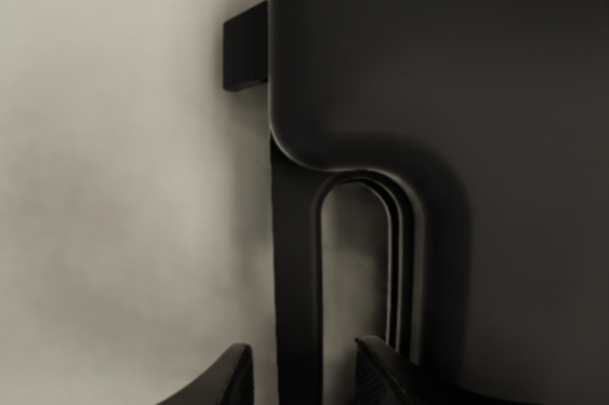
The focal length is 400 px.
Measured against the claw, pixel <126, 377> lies left.
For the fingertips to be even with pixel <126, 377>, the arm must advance 3 cm.
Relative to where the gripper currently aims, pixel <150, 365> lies 6 cm to the left and 2 cm down.
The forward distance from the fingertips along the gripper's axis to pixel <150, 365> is 3 cm.
